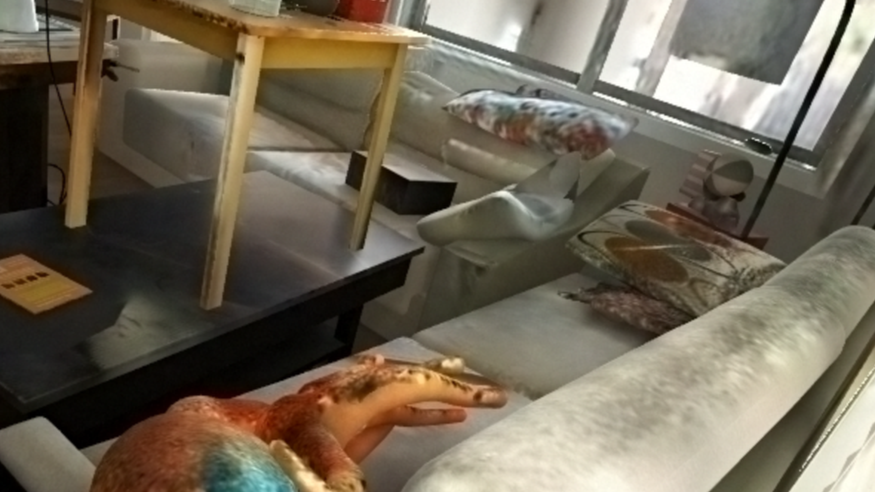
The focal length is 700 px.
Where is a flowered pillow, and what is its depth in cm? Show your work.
Pixel: (510, 122)
Opposite edges: (445, 105), (622, 139)
Size in the image = sqrt((622 - 445)^2 + (139 - 105)^2) = 180 px
Real size ≈ 66.9 cm
Depth = focal length * real size / size in the image = 700 * 66.9 / 180 = 260.2 cm
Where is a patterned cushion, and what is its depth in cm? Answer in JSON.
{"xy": [699, 271], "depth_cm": 179.5}
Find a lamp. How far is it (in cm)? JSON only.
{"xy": [771, 21], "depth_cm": 194.1}
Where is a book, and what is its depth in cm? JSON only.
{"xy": [34, 289], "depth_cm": 131.0}
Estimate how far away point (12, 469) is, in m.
0.777
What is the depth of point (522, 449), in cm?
55.8
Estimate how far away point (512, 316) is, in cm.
179.6
